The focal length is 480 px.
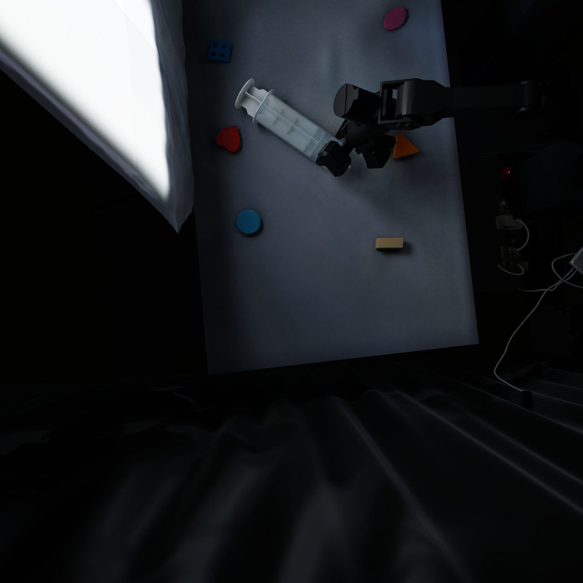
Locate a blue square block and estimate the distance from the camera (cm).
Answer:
[222,52], 108.9 cm

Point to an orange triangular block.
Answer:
(403, 146)

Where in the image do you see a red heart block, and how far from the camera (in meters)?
(232,134), 1.079 meters

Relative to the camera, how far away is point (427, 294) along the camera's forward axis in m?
1.093

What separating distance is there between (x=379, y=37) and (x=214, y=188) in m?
0.517

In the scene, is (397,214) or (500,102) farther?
(397,214)

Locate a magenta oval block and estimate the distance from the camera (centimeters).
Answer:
[392,22], 110.4 centimeters

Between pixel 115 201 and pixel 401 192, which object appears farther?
pixel 115 201

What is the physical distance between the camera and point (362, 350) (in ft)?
3.556

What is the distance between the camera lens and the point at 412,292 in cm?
109.2

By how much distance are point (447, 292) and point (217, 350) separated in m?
0.533

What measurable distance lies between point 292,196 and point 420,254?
320 mm

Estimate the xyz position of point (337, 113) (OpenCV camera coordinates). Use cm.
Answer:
(8.2, -31.6, 85.7)

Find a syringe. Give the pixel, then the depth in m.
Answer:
(300, 138), 1.032 m

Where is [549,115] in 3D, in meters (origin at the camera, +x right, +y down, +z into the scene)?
(0.439, -0.298, 0.819)

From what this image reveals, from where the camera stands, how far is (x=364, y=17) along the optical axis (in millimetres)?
1112

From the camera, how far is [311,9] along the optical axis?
3.639 ft

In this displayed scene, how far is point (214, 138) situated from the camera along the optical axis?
42.98 inches

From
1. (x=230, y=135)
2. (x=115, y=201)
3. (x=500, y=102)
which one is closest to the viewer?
(x=500, y=102)

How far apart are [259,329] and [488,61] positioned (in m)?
1.096

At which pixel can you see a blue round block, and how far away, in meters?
(249,219), 1.073 meters

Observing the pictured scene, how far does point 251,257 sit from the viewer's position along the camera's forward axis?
108.4 centimetres

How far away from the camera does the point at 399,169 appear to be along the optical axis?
110.1 centimetres
